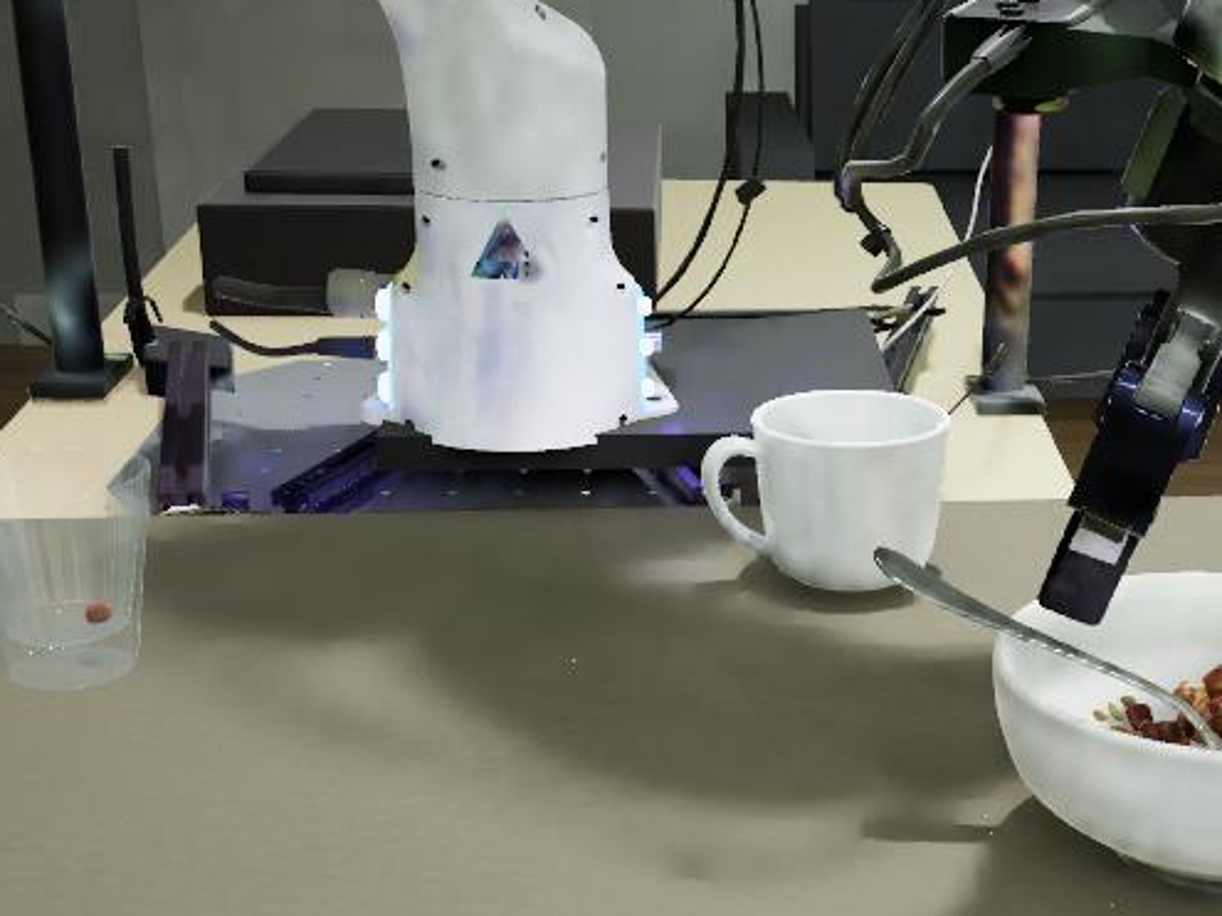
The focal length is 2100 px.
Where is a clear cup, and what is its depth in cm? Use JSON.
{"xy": [20, 537], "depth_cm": 80.2}
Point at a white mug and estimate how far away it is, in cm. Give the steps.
Pixel: (828, 455)
Opposite edges: (701, 473), (940, 500)
Size in pixels = √((940 - 701)² + (500 - 473)²) = 241 px
Physical size ≈ 10.8 cm
Depth = focal length × physical size / size in pixels = 2100 × 10.8 / 241 = 94.1 cm
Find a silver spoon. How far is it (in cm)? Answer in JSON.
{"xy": [1008, 625], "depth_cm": 72.6}
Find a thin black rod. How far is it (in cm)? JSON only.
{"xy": [132, 245], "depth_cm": 143.7}
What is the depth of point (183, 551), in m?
0.993
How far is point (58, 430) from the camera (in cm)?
137.7
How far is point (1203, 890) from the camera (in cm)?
70.0
